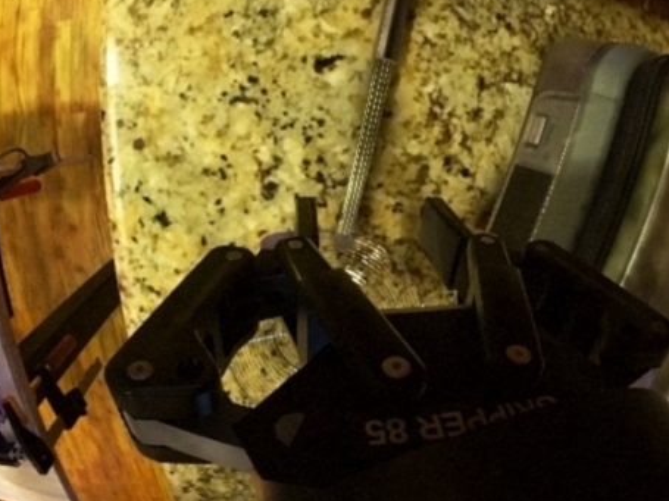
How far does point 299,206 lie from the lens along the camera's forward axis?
15.1 cm

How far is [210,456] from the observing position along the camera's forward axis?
0.244 ft

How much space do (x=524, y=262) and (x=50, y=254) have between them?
1.428 metres

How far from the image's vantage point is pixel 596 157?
8.66 inches

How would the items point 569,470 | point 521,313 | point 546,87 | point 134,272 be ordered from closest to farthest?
point 569,470
point 521,313
point 546,87
point 134,272

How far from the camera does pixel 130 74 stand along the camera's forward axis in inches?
9.76

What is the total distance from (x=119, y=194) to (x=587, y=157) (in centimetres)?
31.7

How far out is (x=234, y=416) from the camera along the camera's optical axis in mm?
76

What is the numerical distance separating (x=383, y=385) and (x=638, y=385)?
0.073m

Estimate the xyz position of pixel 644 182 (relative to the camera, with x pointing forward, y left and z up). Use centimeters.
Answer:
(19.2, -17.8, 3.3)

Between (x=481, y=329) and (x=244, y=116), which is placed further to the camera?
(x=244, y=116)

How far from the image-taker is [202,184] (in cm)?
27.8

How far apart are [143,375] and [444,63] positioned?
27.7 centimetres

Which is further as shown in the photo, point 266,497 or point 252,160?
point 252,160

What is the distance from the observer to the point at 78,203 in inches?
44.06

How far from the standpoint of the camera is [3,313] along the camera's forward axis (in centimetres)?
35.5

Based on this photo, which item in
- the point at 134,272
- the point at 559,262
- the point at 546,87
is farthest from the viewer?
the point at 134,272

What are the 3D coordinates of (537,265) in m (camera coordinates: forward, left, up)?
(0.120, -0.063, -0.006)

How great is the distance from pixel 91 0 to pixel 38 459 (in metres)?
1.190

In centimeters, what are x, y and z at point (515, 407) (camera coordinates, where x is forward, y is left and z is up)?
(7.1, -3.4, -3.0)

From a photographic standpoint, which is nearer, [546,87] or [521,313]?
[521,313]

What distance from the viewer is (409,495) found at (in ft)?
0.122

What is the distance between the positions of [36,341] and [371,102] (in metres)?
0.595
